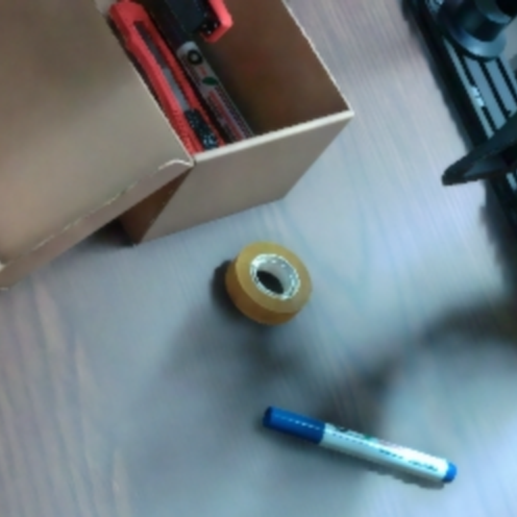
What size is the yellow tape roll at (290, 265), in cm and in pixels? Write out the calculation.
Physical size ≈ 5.4 cm
Edge pixels: (239, 254), (298, 312)
Size in pixels = √((298 − 239)² + (312 − 254)²) = 83 px
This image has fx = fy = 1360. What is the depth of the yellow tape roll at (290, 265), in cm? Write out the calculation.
Depth = focal length × physical size ÷ size in pixels = 1360 × 5.4 ÷ 83 = 88.5 cm
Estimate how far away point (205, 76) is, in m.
0.95
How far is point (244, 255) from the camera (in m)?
0.90
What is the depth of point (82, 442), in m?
0.80
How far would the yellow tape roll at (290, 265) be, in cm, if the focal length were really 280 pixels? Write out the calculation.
Depth = focal length × physical size ÷ size in pixels = 280 × 5.4 ÷ 83 = 18.2 cm
